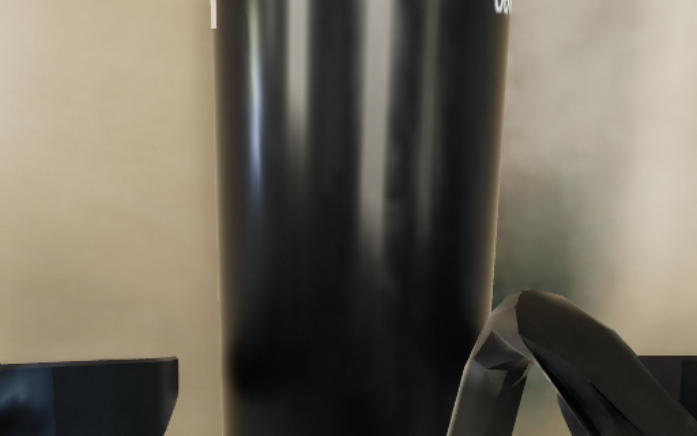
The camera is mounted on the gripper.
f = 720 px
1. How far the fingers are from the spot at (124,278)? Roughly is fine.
8 centimetres
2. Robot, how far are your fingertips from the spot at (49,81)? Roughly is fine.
12 centimetres
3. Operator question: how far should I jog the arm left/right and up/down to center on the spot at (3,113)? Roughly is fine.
left by 10 centimetres / up by 6 centimetres
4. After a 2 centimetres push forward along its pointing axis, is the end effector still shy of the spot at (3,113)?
yes
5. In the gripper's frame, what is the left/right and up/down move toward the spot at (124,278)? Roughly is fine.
left by 7 centimetres / up by 1 centimetre
